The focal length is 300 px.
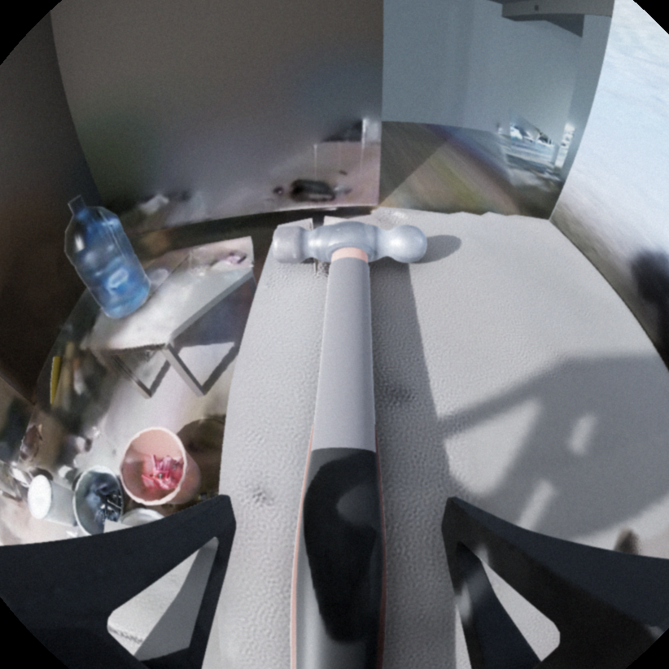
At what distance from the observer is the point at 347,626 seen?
0.208 ft

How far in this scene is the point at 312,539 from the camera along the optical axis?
0.086 metres

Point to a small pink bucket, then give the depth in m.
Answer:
[153,461], 0.890 m

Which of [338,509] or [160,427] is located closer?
[338,509]

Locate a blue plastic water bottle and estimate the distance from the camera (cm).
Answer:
(123, 282), 93.0 cm

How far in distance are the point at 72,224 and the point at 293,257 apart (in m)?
1.078

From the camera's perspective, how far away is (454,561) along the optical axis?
6.4cm

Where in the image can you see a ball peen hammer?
(345, 664)

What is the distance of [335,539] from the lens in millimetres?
84

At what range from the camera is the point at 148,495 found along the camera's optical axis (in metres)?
0.854

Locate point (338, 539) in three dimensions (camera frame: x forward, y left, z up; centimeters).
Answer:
(8.4, -0.1, -6.8)

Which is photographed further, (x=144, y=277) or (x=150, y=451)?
(x=144, y=277)

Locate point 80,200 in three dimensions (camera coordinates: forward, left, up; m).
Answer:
(0.713, 0.888, 0.457)

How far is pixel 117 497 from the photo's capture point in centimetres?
81.1

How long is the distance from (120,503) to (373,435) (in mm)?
1224

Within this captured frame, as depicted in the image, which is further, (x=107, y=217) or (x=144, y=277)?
(x=144, y=277)

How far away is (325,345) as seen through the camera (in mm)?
145

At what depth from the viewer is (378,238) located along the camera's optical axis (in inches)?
7.70

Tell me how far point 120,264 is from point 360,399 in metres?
1.143

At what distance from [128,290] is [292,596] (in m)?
1.206
